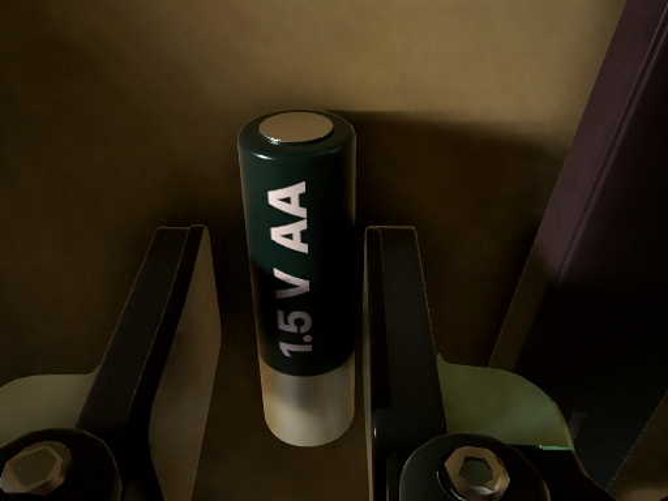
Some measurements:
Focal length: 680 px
the spot at (394,352) vs the battery at (296,377) nearer camera = spot at (394,352)
the spot at (650,235) camera distance (cm) = 8.6
the spot at (445,90) depth (from camera) (cm) = 8.8
